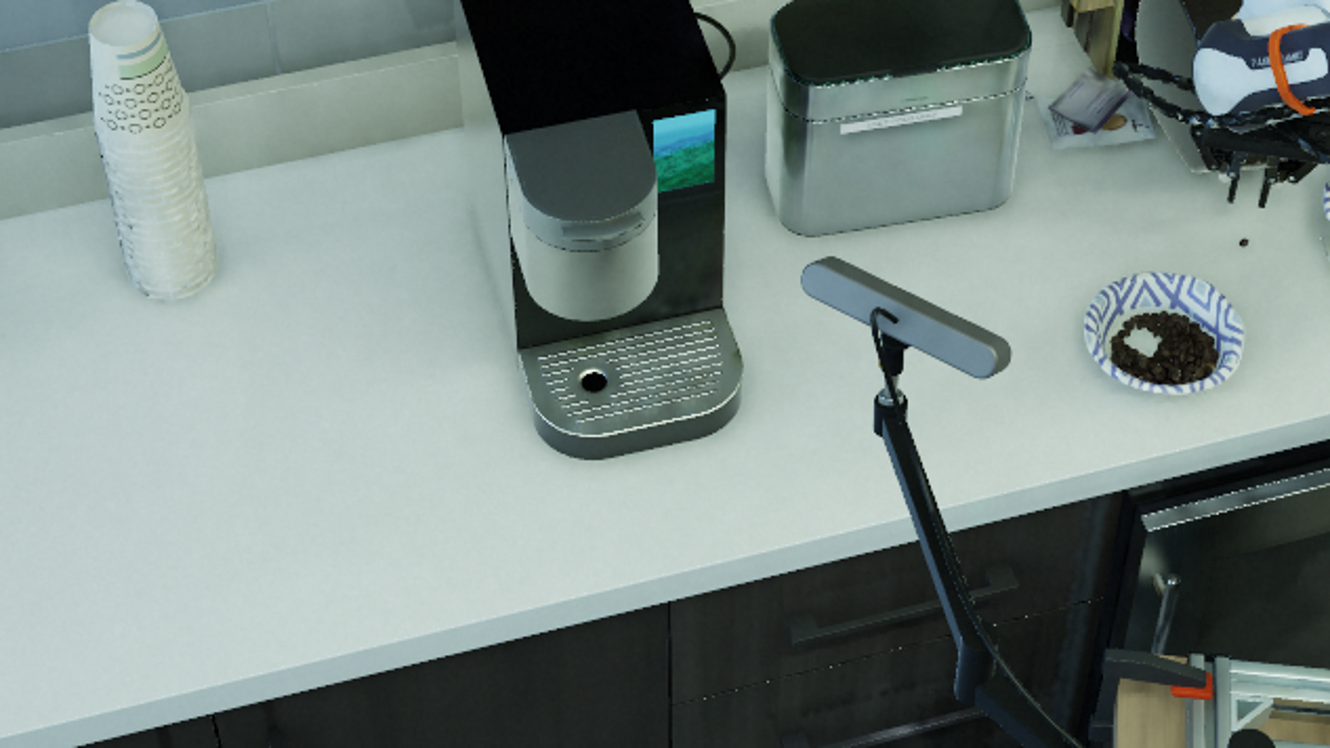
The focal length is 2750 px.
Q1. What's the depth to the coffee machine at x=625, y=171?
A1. 7.7ft.

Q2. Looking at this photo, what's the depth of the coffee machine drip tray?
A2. 8.4ft.

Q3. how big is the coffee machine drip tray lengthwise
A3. 0.7ft.

